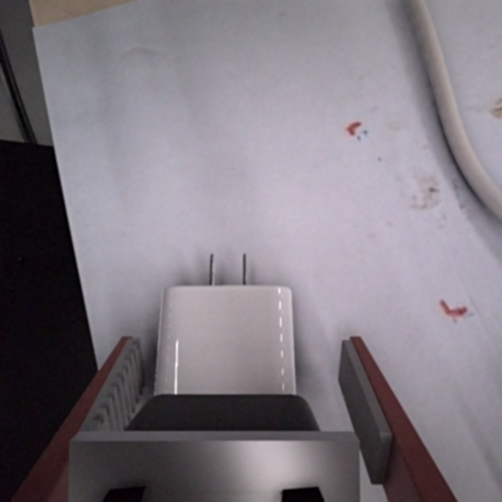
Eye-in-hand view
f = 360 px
Is the spot at (157,318) or the white power strip cord nearer my end effector?
(a) the spot at (157,318)
(b) the white power strip cord
a
From the fingertips, how far forward (along the gripper axis) is the spot at (416,195)?
(a) 1.5 inches
(b) 0.9 inches
(c) 2.4 inches
c
Along the gripper's forward direction, how far do the fingertips have left to the spot at (83,302)?
(a) 12.3 inches
(b) 20.3 inches
(c) 33.5 inches
a
Exercise: find the lateral displacement from the fingertips to the spot at (83,302).
(a) right 8.5 inches
(b) left 8.5 inches
b
